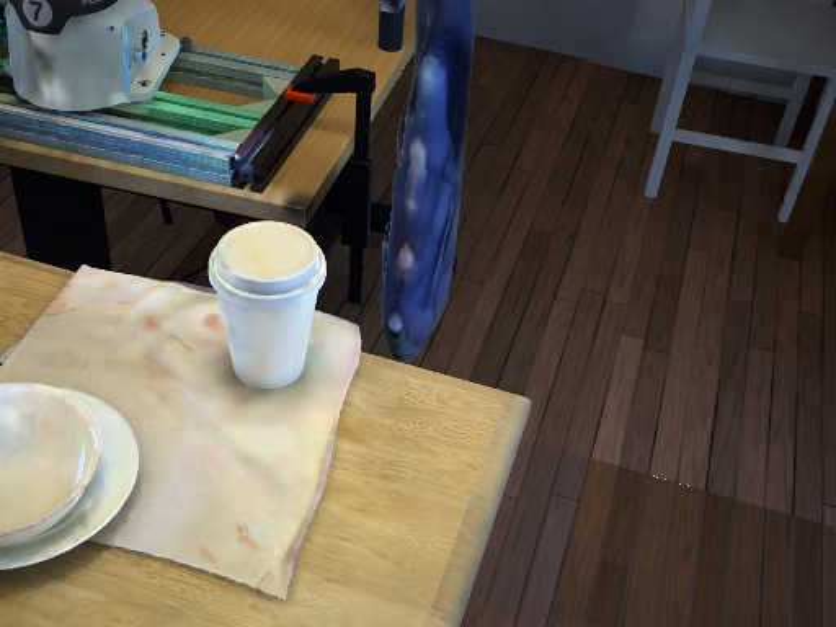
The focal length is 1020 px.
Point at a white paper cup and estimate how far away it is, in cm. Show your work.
Pixel: (265, 335)
Endpoints: (227, 340), (308, 339)
Size in the image = sqrt((308 - 227)**2 + (340 - 339)**2) = 81 px
True size ~ 6.4 cm
Depth = focal length * true size / size in the image = 1020 * 6.4 / 81 = 80.6 cm
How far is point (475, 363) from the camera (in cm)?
222.3
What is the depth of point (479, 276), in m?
2.46
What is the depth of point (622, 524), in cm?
191.3
